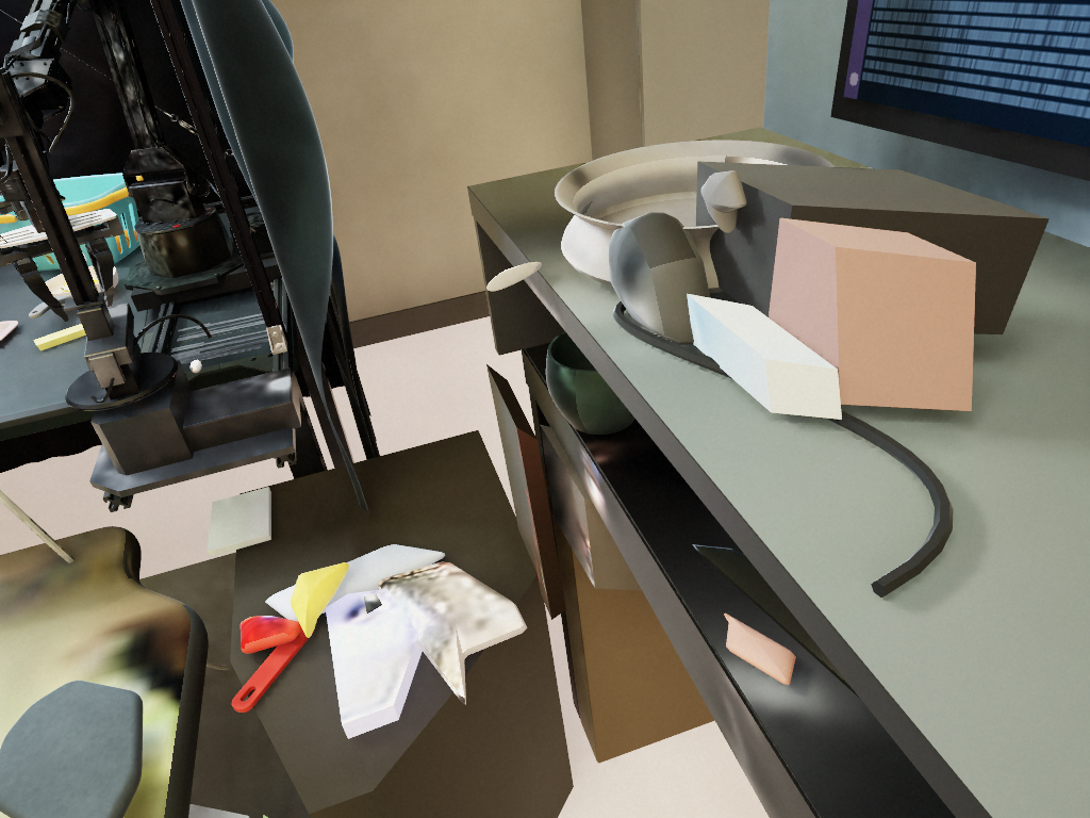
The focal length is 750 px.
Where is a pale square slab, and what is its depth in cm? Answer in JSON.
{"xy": [231, 533], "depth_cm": 108.8}
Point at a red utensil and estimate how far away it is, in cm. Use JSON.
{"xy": [279, 658], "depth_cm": 89.3}
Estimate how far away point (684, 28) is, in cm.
199.3
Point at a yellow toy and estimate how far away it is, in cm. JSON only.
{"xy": [313, 584], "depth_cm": 91.0}
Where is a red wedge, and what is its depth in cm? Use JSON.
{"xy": [254, 638], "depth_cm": 89.6}
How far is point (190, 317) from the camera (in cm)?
79.9
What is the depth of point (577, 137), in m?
2.54
